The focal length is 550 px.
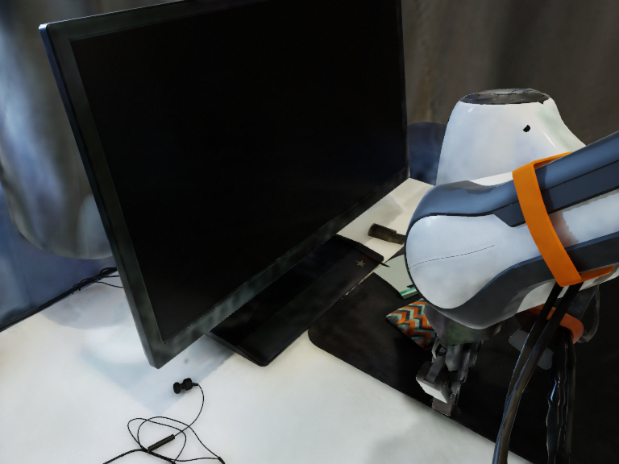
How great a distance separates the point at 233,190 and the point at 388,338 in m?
0.290

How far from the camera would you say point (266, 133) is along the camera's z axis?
640 millimetres

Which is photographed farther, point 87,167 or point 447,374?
point 447,374

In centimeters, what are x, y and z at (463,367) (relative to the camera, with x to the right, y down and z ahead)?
(15.7, 13.8, 55.7)

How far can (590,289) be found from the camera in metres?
0.517

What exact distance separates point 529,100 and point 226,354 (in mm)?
475

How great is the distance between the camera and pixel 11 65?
557mm

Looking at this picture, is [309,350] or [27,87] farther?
[309,350]

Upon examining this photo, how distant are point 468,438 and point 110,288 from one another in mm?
540

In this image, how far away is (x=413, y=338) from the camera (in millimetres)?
712

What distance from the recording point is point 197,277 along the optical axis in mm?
591

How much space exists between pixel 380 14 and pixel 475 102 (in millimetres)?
427

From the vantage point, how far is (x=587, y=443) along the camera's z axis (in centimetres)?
58.8

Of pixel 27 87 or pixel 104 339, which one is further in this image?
pixel 104 339

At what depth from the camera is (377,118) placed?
0.837 meters

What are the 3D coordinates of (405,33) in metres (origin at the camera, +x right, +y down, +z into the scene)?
(0.165, -0.340, 0.936)

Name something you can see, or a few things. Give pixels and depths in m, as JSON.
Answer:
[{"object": "dark memory stick", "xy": [389, 238], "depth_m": 0.930}, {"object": "black monitor", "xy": [230, 200], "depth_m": 0.611}]

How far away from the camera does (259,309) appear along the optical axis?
75.9cm
